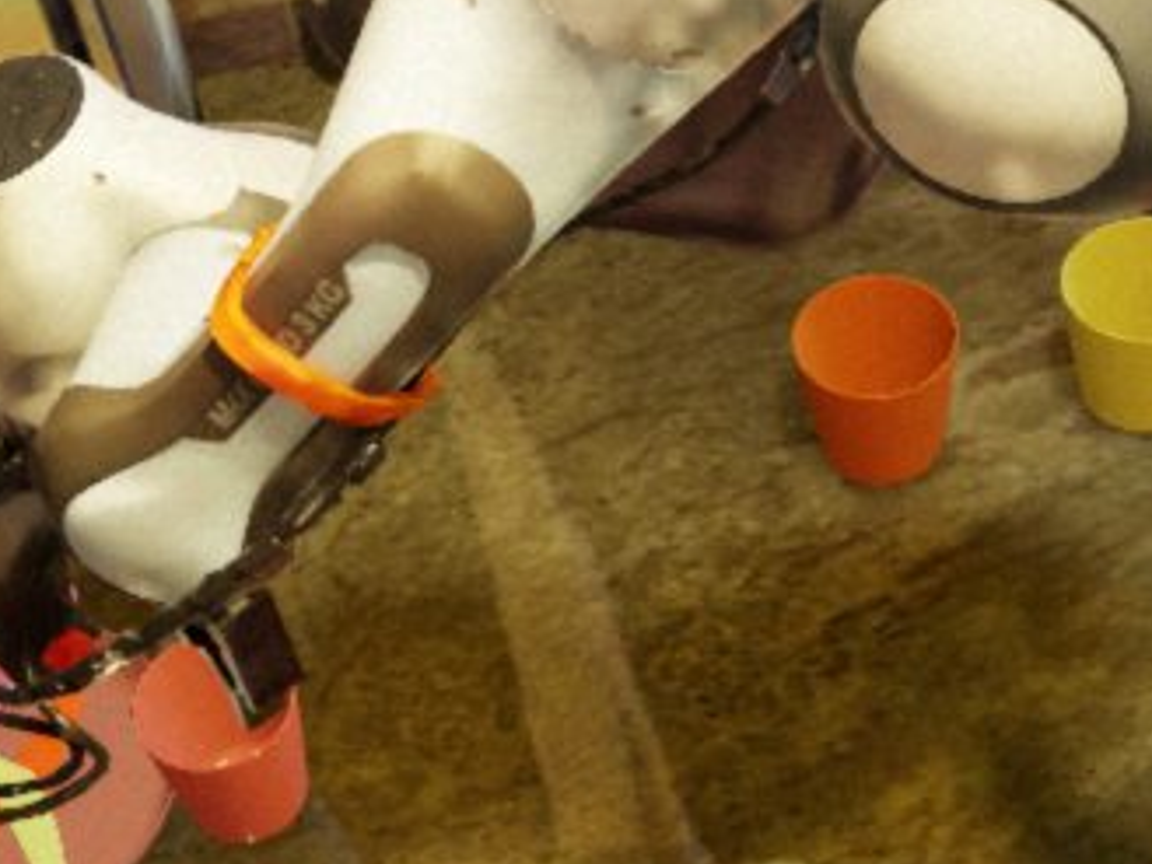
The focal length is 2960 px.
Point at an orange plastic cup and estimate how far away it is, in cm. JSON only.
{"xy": [856, 348], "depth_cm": 145.0}
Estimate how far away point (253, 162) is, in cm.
105.7
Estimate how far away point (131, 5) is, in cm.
150.6
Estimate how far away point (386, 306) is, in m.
0.907
